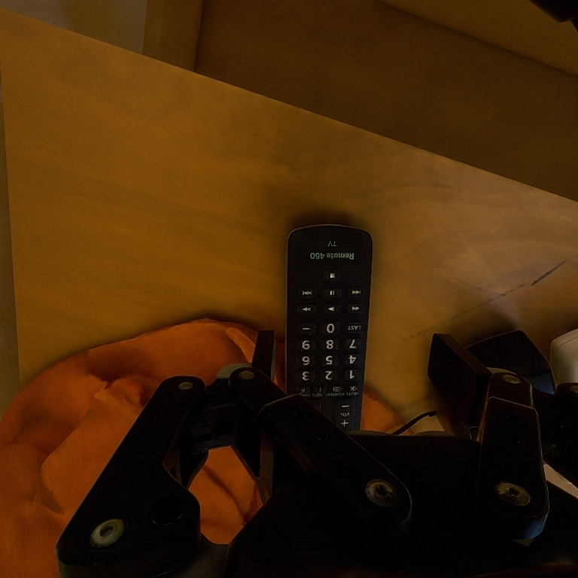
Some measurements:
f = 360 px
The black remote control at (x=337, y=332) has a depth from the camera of 218 mm.
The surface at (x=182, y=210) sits 216 mm from the camera.
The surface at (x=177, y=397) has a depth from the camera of 103 mm.
